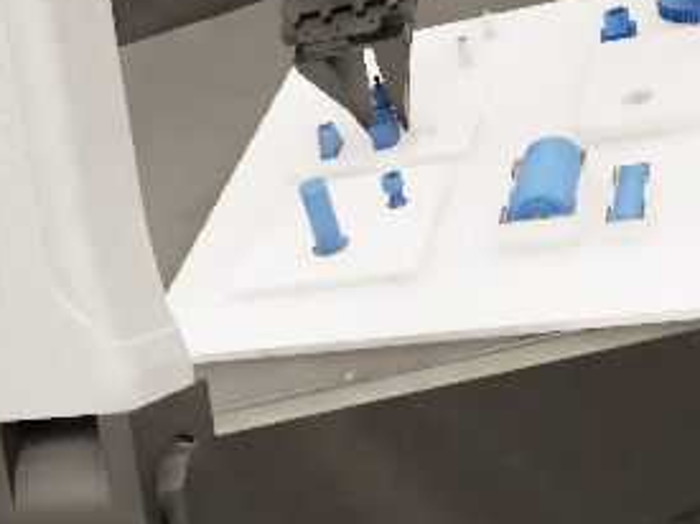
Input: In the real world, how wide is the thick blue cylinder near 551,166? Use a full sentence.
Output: The thick blue cylinder near 551,166 has a width of 33 millimetres.
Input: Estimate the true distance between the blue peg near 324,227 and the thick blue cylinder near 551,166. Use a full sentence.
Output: The distance of the blue peg near 324,227 from the thick blue cylinder near 551,166 is about 124 millimetres.
